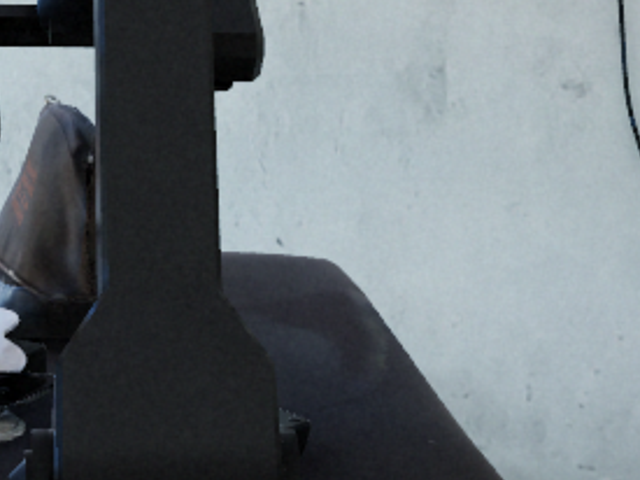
<question>Tell me how far into the scene the black electrical accessory @ (31, 383) sits, measured from the camera. [meters] Reply in plain English.</question>
<answer>The distance between the lens and the black electrical accessory @ (31, 383) is 1.073 m.</answer>
<question>Check whether the spot at (24, 171) lies at a greater depth than the spot at (178, 10).</question>
<answer>Yes.</answer>
<question>Which sits further from the lens, the spot at (203, 283) or the spot at (285, 294)? Reply in plain English.</question>
<answer>Ranking the spot at (285, 294) and the spot at (203, 283) by depth, the farther comes out as the spot at (285, 294).</answer>
<question>Judging from the image, how far is the black electrical accessory @ (31, 383) from the spot at (189, 196), in meters? Reply in plain English.</question>
<answer>A straight line from the black electrical accessory @ (31, 383) to the spot at (189, 196) would be 0.415 m long.</answer>
<question>Give the 3D distance separating the spot at (10, 404) and the spot at (203, 283). [meters] Reply in plain English.</question>
<answer>The real-world distance between the spot at (10, 404) and the spot at (203, 283) is approximately 0.419 m.</answer>
<question>Figure out whether the spot at (189, 196) or the spot at (10, 404) is nearer the camera. Reply in plain English.</question>
<answer>Of the spot at (189, 196) and the spot at (10, 404), the one nearer the lens is the spot at (189, 196).</answer>
